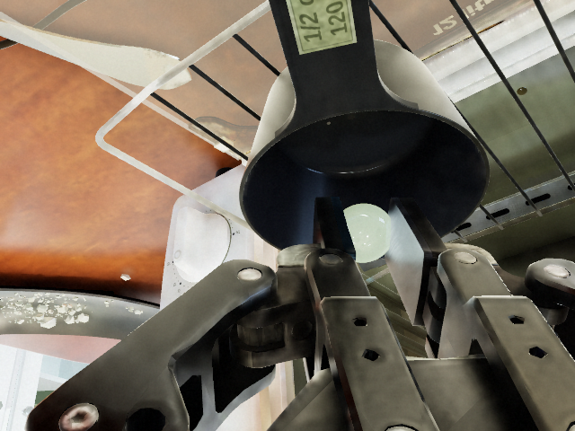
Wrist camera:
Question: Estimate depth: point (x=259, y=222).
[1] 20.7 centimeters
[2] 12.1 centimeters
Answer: [1]

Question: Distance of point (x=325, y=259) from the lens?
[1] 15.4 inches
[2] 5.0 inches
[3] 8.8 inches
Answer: [2]

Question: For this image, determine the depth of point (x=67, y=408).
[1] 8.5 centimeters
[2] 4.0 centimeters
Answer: [1]

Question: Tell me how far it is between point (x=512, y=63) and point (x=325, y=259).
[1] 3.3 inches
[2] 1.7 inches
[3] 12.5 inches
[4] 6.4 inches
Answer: [4]

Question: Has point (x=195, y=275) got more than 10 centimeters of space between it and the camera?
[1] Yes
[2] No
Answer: [1]

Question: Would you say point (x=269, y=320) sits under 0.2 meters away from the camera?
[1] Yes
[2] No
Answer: [1]

